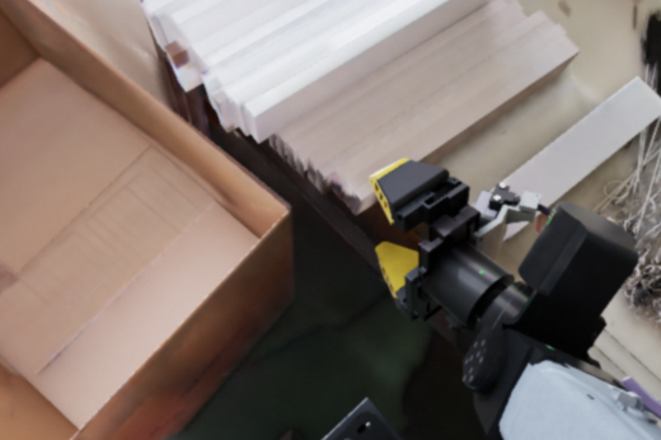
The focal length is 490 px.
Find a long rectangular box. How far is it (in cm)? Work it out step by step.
Pixel: (594, 143)
Edge pixels: (570, 127), (599, 164)
Size in pixels = sqrt((599 - 570)**2 + (164 - 127)**2) = 47 px
Physical size ~ 5.2 cm
Depth = focal length * physical size / size in pixels = 490 * 5.2 / 47 = 54.2 cm
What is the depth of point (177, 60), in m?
0.45
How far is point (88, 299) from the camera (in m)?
0.78
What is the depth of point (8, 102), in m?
0.87
